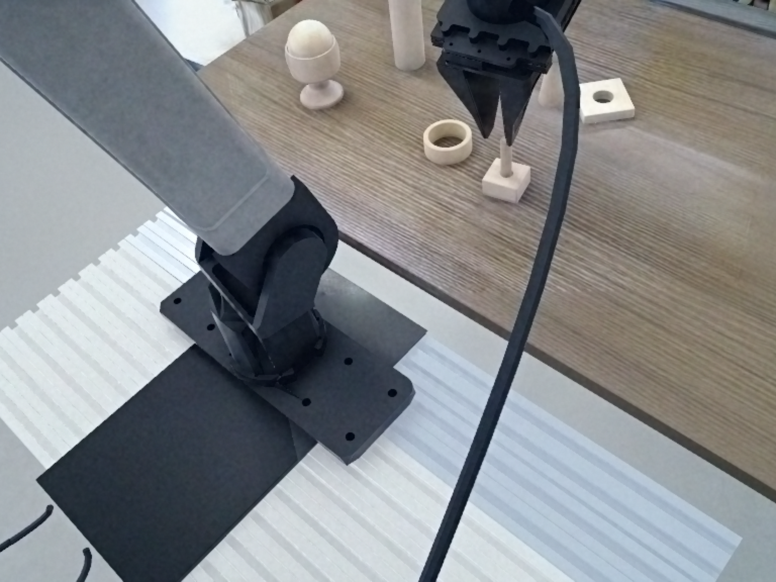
Can you estimate how far the light cylinder at <409, 29> is from the light square block at <490, 186> in centimeters? Say it as you would aloud. -> nineteen centimetres
How far does the white square plate at <588, 93> lie from the point of view of this shot in centimeters? Say it as you would aloud. -> sixty-six centimetres
At what distance from the camera does the light wooden egg cup appear in centimeters? Say it as you would aloud. -> seventy-one centimetres
What gripper opening do I need for the light wooden ring in centimeters? Say it as you would aloud. -> four centimetres
Estimate the real-world distance between the light wooden egg cup at <329, 92> and the white square plate at <588, 93>. Measure in centimeters. Say it as you would aloud. -> twenty-three centimetres
